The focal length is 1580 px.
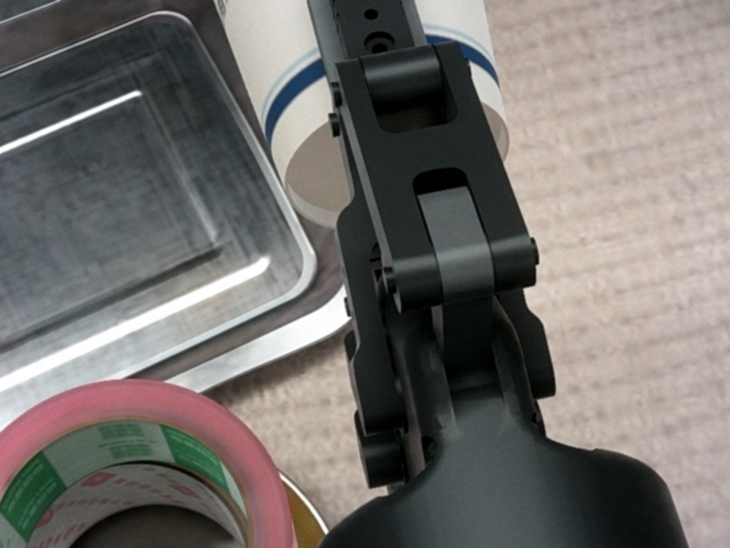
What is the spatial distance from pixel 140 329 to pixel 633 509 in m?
0.336

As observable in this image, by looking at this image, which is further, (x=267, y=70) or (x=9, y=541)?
(x=9, y=541)

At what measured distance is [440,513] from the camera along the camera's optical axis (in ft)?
0.919

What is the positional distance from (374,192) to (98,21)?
39.1 cm

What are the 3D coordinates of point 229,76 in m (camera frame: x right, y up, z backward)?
(-0.054, 0.079, -0.635)

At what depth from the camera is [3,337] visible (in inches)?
23.38

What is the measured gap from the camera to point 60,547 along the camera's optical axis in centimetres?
55.0

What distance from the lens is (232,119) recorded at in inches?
24.80

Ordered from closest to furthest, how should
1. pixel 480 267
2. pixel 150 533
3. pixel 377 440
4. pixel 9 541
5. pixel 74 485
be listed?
pixel 480 267
pixel 377 440
pixel 9 541
pixel 74 485
pixel 150 533

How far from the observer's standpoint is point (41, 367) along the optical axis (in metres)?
0.589

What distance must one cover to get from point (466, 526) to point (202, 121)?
1.235 ft

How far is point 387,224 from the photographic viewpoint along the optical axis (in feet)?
0.902

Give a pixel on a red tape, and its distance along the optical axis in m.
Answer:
(131, 426), 0.485 m

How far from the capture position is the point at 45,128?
629 millimetres

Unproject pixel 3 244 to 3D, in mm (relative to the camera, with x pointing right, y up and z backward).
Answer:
(-138, 11, -609)

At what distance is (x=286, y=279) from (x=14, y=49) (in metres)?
0.148

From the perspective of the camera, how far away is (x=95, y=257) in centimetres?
60.7

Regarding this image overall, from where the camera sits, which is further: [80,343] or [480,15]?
[80,343]
